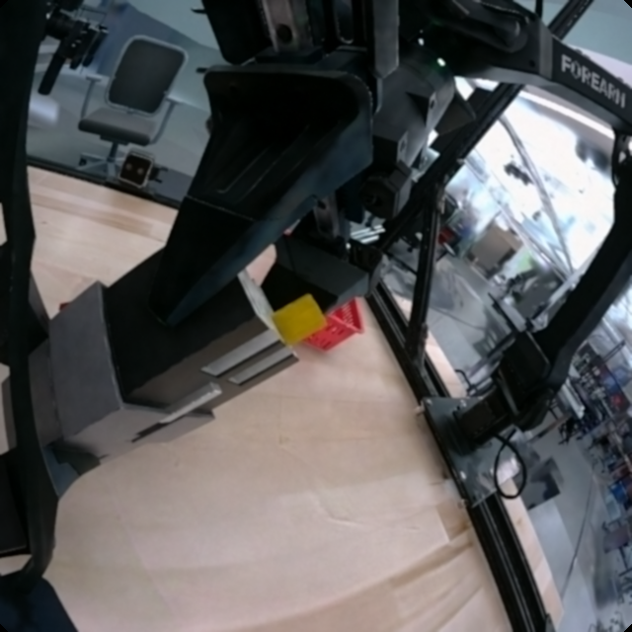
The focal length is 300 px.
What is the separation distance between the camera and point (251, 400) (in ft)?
0.82

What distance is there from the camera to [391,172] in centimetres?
11.1

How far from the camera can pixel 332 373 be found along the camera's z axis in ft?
1.11

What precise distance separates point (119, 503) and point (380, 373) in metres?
0.34

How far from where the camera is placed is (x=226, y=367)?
0.317 ft

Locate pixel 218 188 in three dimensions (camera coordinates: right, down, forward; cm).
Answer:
(-2.7, -3.5, 7.6)

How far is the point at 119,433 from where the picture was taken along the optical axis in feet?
0.28

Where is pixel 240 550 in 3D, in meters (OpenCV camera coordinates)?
(-0.049, 0.152, 0.152)

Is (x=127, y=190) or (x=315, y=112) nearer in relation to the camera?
(x=315, y=112)

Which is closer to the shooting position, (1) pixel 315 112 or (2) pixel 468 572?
(1) pixel 315 112

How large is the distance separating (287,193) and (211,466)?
19.2cm

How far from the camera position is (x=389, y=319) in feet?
1.63

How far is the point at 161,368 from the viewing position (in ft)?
0.24

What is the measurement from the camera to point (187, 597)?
110 millimetres

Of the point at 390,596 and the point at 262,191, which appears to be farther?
the point at 390,596

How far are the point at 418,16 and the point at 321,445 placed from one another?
12.65 inches

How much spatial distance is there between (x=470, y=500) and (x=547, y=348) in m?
0.19
